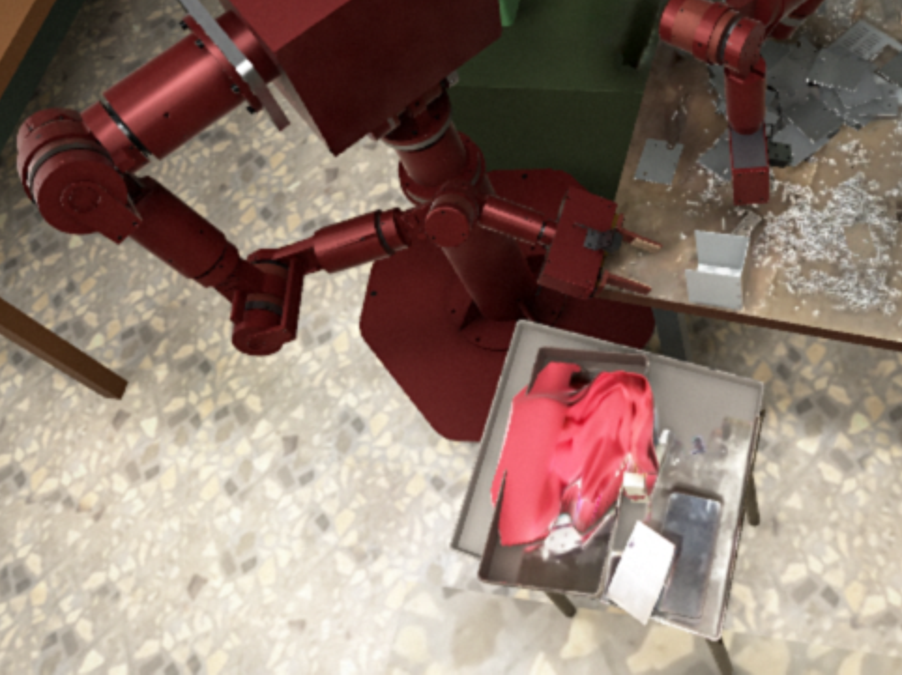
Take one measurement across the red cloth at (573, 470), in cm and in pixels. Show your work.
Real size: about 24.6 cm
Edge pixels: (567, 363), (577, 528)
Size in pixels = sqrt((577 - 567)^2 + (528 - 363)^2) = 165 px
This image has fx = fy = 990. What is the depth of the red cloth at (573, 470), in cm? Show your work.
Distance = focal length * real size / size in pixels = 990 * 24.6 / 165 = 147.6 cm
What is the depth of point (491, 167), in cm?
231.4
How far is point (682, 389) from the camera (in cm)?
149.7
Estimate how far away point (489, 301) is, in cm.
191.7
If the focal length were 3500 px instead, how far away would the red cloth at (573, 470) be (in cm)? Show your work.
Distance = focal length * real size / size in pixels = 3500 * 24.6 / 165 = 521.8 cm
